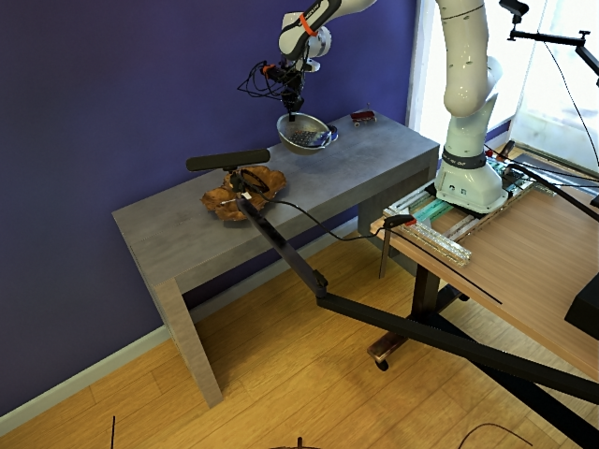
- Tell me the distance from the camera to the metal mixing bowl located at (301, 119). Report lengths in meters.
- 1.58 m
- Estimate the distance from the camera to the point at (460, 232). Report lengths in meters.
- 1.23 m
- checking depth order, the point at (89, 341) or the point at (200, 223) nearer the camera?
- the point at (200, 223)
